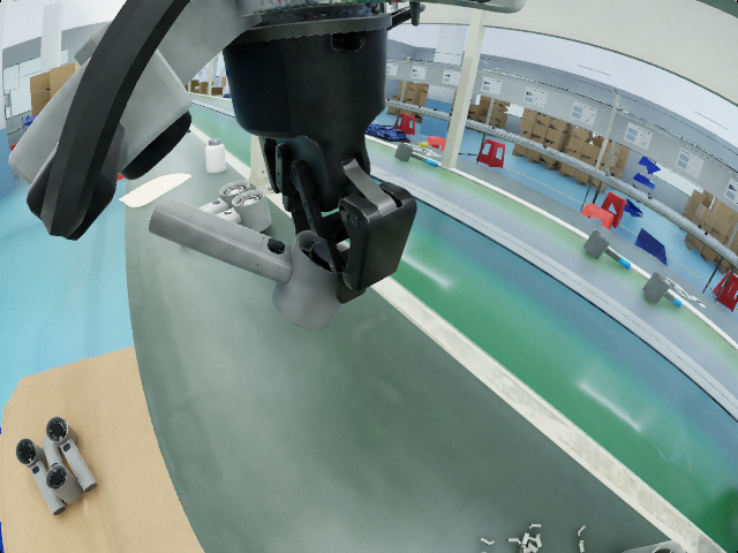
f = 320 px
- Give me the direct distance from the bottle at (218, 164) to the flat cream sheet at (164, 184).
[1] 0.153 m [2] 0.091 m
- [1]
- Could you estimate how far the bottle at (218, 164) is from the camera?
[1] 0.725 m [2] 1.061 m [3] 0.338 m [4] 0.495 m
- [1]
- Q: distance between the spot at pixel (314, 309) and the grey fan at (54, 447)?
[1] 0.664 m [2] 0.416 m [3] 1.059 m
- [1]
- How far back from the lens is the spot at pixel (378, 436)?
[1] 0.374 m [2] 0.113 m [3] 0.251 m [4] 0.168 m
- [3]
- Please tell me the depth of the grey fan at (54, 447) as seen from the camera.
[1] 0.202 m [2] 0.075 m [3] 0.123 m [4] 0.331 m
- [4]
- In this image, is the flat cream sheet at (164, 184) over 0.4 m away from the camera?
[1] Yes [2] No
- [1]
